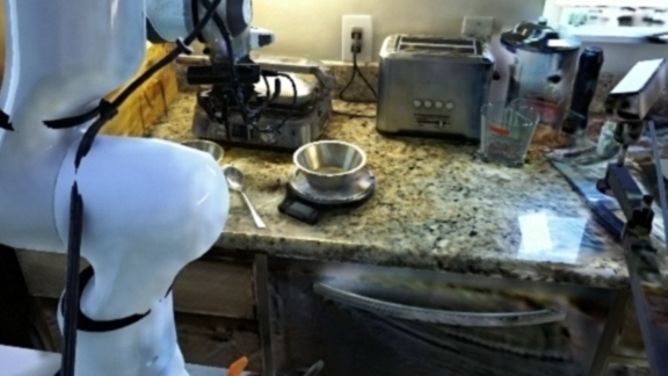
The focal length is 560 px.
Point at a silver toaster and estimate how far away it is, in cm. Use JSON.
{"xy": [458, 69], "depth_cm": 119.9}
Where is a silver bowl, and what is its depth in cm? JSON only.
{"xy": [345, 160], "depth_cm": 111.1}
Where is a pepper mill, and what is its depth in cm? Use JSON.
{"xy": [578, 106], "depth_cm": 121.1}
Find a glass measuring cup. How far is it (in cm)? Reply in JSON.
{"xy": [509, 144], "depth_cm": 115.5}
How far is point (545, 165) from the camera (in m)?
1.183
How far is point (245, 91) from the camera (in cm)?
104.6
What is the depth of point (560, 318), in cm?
95.5
